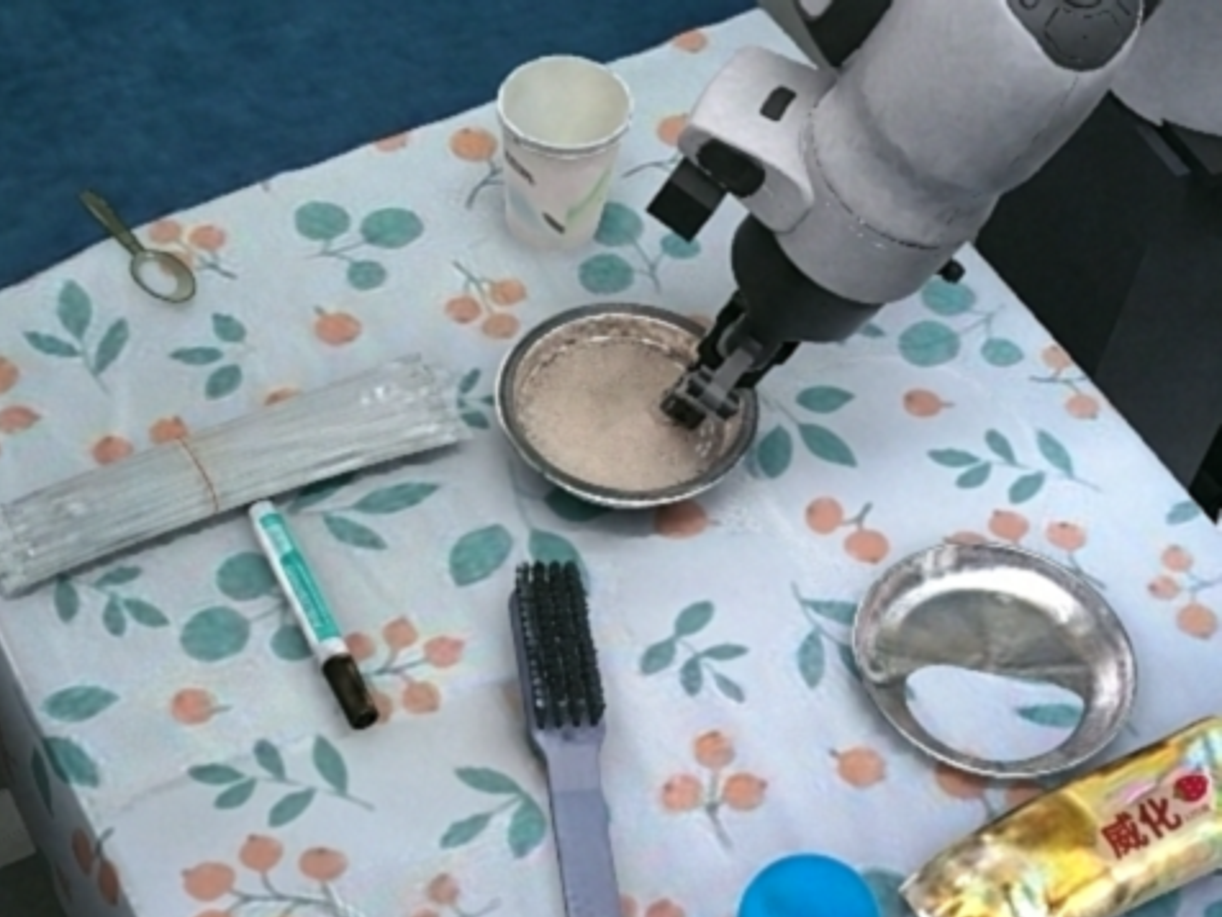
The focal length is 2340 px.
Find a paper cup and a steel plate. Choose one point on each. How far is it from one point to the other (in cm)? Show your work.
Paper cup: at (545, 91), depth ≈ 128.0 cm
Steel plate: at (992, 610), depth ≈ 116.6 cm
Difference in the image plane ≈ 35.7 cm
Depth difference = 128.0 - 116.6 = 11.4 cm
Total distance = sqrt(difference in the image plane^2 + depth difference^2) = sqrt(35.7^2 + 11.4^2) = 37.5 cm
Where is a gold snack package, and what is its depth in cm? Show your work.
Location: (987, 892)
Edges: (1053, 788), (1112, 916)
Size in the image = sqrt((1112 - 1053)^2 + (916 - 788)^2) = 141 px
Real size ≈ 6.4 cm
Depth = focal length * real size / size in the image = 2340 * 6.4 / 141 = 106.2 cm
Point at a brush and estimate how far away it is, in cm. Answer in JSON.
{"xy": [578, 717], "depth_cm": 109.7}
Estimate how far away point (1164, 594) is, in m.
1.18
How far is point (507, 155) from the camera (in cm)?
126.1
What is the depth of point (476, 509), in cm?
119.4
